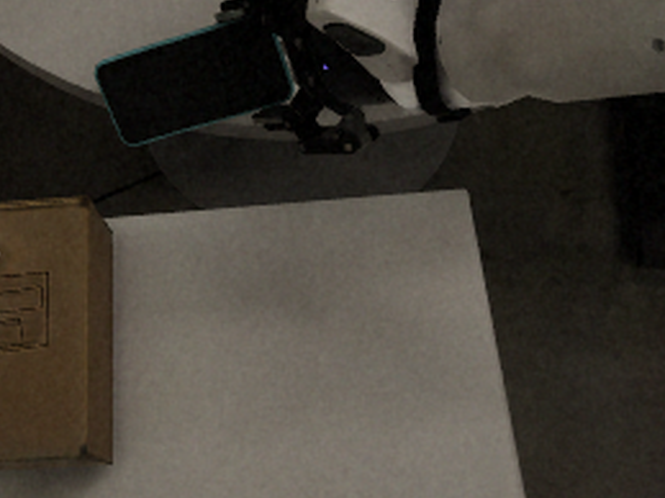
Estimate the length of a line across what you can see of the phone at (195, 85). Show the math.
Real size ≈ 7.0 cm
Opposite edges: (180, 36), (208, 125)
Apparent size = sqrt((208 - 180)^2 + (125 - 36)^2) = 93 px
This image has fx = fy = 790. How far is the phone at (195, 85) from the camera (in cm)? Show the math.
Depth = focal length * real size / apparent size = 790 * 7.0 / 93 = 59.5 cm
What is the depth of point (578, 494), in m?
1.238
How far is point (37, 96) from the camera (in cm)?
154.3
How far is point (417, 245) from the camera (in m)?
0.619
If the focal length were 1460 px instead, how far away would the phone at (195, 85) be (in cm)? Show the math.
Depth = focal length * real size / apparent size = 1460 * 7.0 / 93 = 109.9 cm
